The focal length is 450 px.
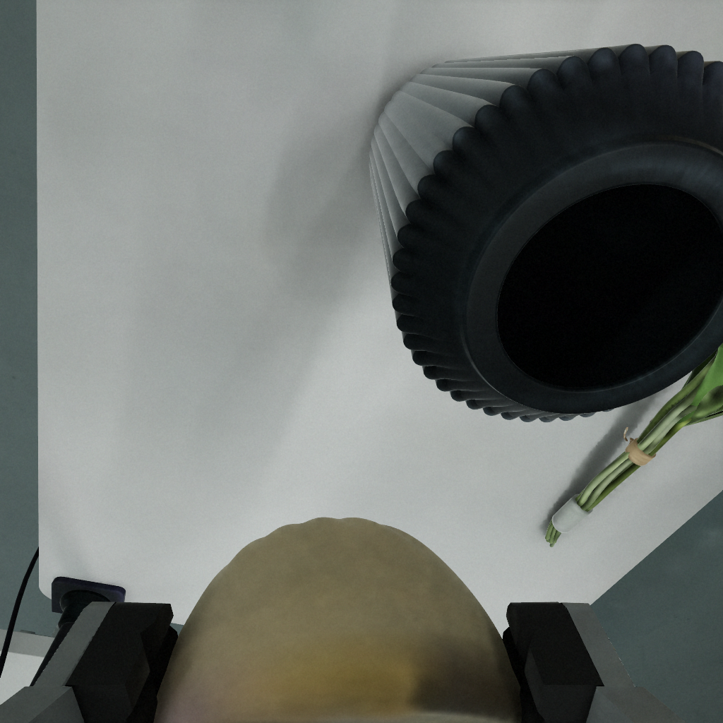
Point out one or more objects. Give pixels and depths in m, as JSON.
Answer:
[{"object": "dark ribbed vase", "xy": [534, 218], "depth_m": 0.093}]

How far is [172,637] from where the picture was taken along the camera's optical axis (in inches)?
3.57

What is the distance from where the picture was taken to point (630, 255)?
0.552 ft

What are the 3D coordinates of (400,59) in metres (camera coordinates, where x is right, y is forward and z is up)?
(0.021, 0.242, 0.161)

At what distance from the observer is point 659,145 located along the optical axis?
8.6cm

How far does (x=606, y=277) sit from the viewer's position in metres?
0.18

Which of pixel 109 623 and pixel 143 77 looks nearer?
pixel 109 623

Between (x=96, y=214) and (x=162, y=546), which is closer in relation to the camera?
(x=96, y=214)

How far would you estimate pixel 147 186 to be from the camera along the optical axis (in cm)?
27.5

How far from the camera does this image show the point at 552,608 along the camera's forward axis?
85 mm

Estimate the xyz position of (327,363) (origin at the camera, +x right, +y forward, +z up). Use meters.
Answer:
(-0.026, 0.345, -0.001)

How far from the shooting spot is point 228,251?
0.30m

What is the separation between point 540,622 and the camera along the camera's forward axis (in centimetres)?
8.2

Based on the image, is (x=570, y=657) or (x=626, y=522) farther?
(x=626, y=522)

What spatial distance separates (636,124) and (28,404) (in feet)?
5.20

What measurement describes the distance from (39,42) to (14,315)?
3.797 ft

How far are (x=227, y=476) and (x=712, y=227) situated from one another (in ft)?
1.26

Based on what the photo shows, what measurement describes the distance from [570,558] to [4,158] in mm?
1252
